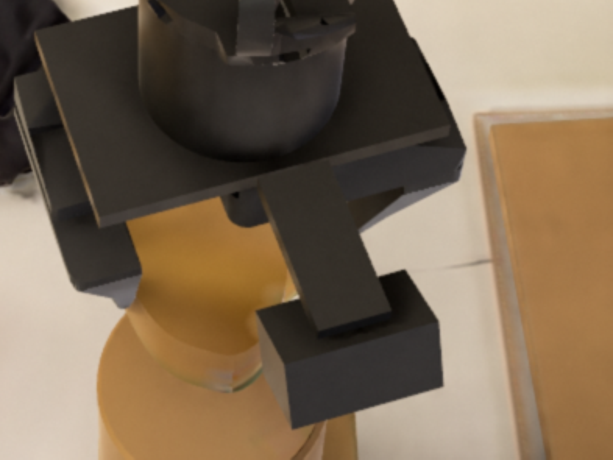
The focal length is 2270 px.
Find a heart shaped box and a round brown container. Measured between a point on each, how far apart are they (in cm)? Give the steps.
Heart shaped box: at (167, 348), depth ~ 69.7 cm
Round brown container: at (106, 435), depth ~ 74.5 cm
Difference across the image ~ 3.9 cm
Depth difference = 74.5 - 69.7 = 4.8 cm
Straight-line distance = sqrt(difference across the image**2 + depth difference**2) = sqrt(3.9**2 + 4.8**2) = 6.2 cm
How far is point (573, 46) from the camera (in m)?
0.952
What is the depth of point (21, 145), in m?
0.906
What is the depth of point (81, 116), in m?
0.634
